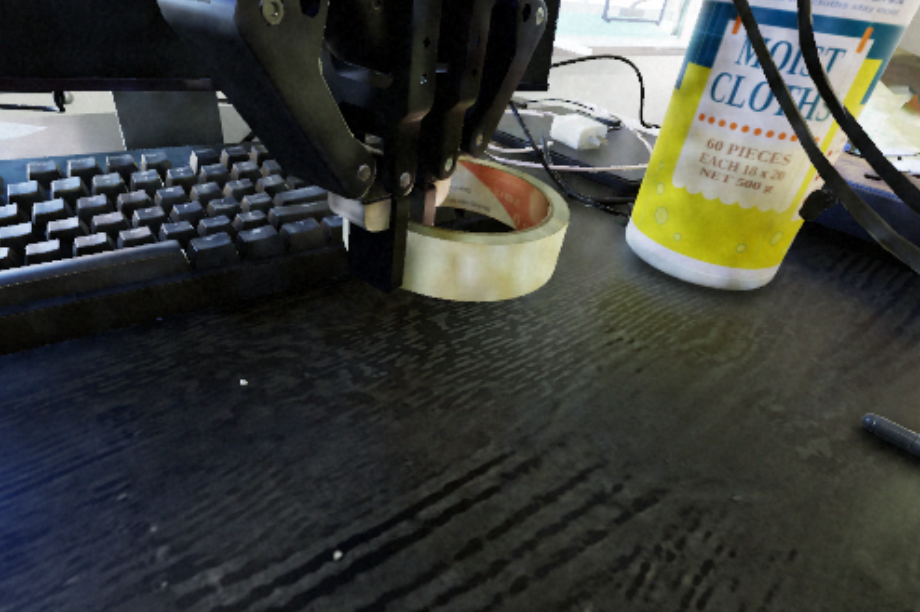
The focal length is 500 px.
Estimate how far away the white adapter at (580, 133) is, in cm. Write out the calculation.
True size ≈ 5.9 cm
Endpoints: (551, 133), (606, 133)
Size in the image = 606 − 551 = 55 px
Distance = focal length × true size ÷ size in the image = 500 × 5.9 ÷ 55 = 53.6 cm
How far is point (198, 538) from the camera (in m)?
0.164
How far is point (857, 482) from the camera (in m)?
0.215
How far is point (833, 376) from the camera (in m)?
0.276
